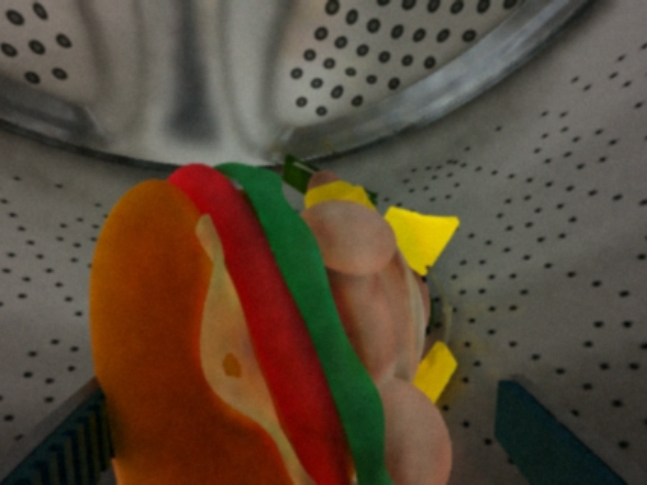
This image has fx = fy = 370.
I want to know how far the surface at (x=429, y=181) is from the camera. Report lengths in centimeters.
25cm, roughly.

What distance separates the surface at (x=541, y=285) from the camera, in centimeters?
Approximately 19cm.

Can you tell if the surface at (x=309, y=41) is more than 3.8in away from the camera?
yep

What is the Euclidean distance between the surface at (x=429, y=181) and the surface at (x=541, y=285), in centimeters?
Roughly 10cm in a straight line.

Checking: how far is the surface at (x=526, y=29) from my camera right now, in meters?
Its depth is about 0.24m.

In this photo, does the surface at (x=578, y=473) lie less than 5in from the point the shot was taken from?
yep

